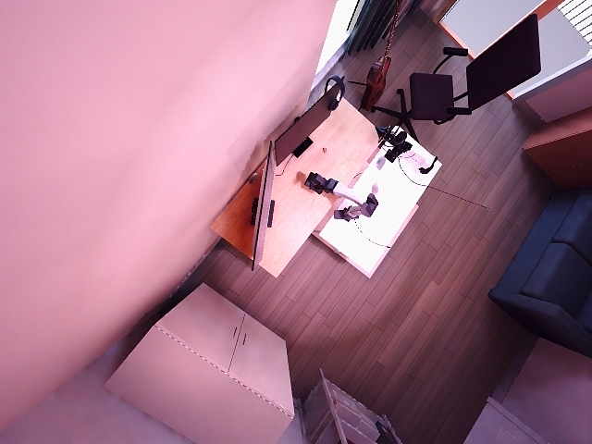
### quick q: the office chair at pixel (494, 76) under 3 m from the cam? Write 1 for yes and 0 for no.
1

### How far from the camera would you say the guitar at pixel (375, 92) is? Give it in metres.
2.04 m

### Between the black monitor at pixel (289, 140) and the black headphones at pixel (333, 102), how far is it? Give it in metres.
0.36 m

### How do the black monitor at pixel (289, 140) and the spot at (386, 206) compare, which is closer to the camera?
the black monitor at pixel (289, 140)

